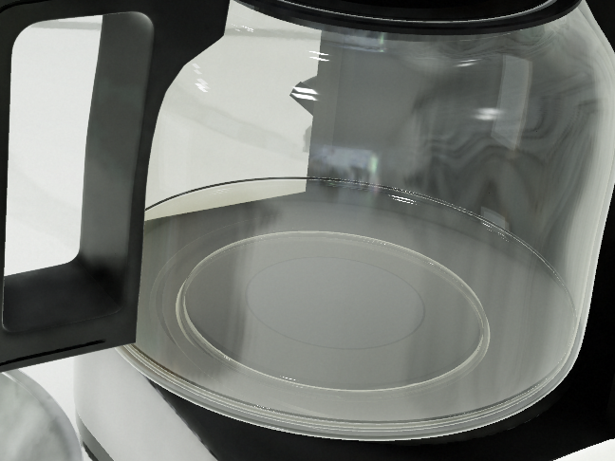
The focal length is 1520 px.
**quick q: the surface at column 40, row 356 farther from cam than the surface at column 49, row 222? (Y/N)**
N.

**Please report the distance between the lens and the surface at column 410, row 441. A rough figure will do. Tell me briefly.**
Roughly 34 centimetres.

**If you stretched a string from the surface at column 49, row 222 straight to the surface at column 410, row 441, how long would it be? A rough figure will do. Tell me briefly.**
About 22 centimetres apart.

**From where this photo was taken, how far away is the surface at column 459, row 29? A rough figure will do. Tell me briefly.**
31 centimetres from the camera.

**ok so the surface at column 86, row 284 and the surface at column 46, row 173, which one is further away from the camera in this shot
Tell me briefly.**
the surface at column 46, row 173

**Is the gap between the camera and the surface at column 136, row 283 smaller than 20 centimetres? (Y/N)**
N.

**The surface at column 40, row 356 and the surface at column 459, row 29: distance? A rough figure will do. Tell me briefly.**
Around 11 centimetres.

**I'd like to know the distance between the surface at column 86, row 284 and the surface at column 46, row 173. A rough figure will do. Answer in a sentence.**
It's about 22 centimetres.

